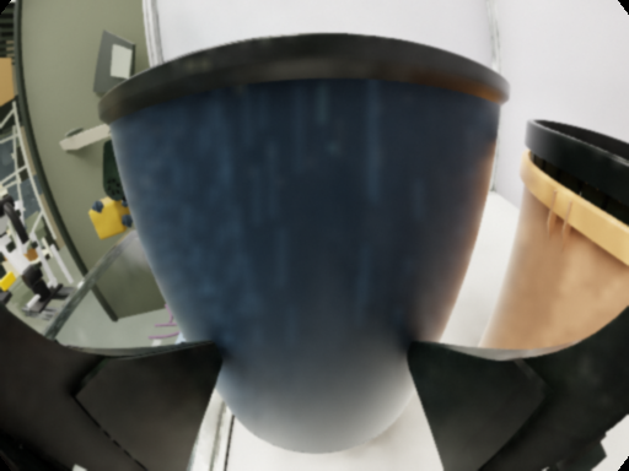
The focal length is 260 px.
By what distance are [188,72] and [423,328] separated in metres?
0.127

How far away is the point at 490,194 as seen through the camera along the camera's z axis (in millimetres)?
717

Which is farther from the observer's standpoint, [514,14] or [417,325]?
[514,14]

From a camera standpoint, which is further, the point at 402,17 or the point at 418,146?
the point at 402,17

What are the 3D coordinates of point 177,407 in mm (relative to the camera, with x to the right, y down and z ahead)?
(-46, 58, 67)

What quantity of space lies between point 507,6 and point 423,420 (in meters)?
1.009

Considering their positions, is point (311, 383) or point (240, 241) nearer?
point (240, 241)

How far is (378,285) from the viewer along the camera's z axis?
8.3cm

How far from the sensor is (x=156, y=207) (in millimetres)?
77

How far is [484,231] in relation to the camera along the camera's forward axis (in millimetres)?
545

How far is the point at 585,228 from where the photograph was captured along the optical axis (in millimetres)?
85

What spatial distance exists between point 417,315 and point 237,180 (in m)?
0.085

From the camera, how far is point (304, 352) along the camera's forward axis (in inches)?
3.76

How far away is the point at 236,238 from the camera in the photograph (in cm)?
7.2

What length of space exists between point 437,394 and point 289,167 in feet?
0.305

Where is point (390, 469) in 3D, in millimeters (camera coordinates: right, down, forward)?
(78, 242, 190)

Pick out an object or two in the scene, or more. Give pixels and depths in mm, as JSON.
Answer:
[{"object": "blue bin", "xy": [317, 304], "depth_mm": 83}]

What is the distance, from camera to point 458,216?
0.274 feet
